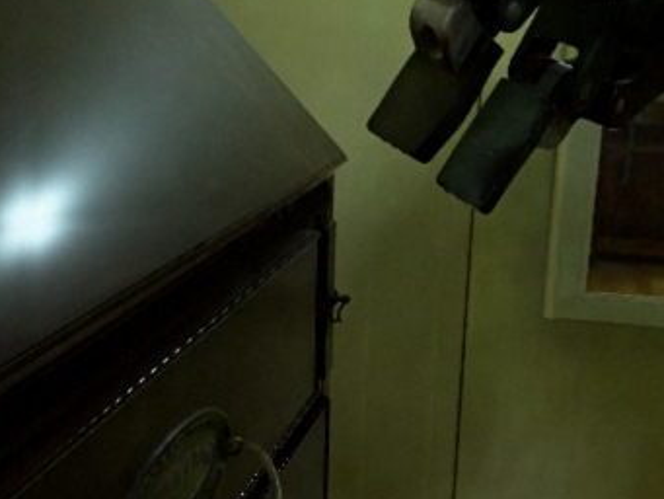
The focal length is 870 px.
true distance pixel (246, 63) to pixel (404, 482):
0.73 m
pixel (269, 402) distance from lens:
0.45 m
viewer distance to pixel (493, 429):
1.04 m
